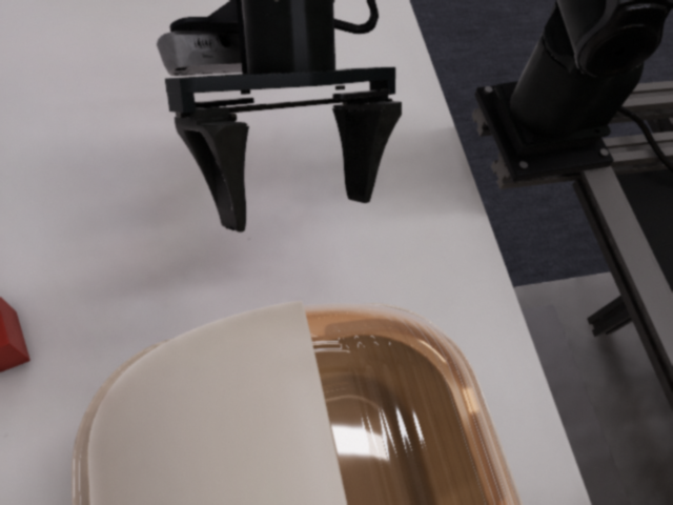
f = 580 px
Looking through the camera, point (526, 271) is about 1.464 m away.
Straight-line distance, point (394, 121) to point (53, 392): 0.358 m.
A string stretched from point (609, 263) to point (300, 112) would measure 0.363 m.
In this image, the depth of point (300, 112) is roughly 0.652 m.
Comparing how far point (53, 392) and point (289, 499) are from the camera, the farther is point (53, 392).
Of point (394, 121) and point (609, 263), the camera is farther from point (609, 263).
